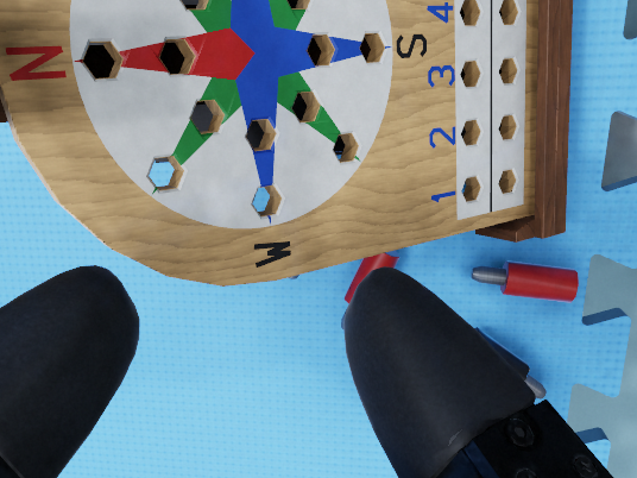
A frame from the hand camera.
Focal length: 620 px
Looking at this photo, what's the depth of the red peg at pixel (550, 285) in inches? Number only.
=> 9.7
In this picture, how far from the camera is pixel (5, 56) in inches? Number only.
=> 5.0
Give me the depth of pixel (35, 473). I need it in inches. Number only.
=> 3.2
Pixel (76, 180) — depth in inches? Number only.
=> 5.5
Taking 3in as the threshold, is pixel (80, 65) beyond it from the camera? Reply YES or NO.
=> YES
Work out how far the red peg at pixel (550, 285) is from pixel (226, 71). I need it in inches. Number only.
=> 6.2
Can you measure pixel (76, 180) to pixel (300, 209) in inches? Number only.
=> 2.4
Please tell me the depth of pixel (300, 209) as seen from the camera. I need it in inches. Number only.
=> 6.9
